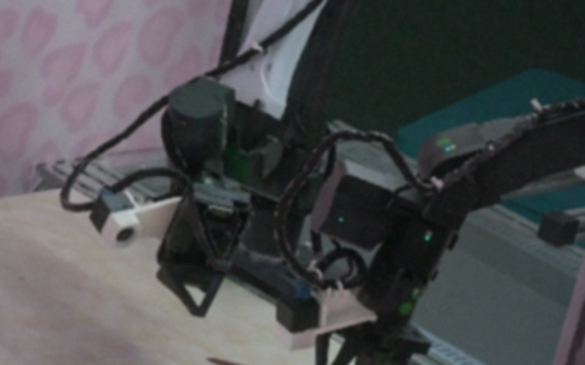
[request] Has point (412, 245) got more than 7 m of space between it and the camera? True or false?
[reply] false
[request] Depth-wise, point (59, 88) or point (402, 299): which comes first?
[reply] point (402, 299)
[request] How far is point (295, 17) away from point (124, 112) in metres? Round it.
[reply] 0.5
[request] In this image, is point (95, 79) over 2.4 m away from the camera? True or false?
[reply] true
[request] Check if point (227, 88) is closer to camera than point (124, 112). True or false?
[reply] true
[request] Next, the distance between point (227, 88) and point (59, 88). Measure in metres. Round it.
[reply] 0.5
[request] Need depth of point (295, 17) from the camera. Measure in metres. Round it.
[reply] 3.4
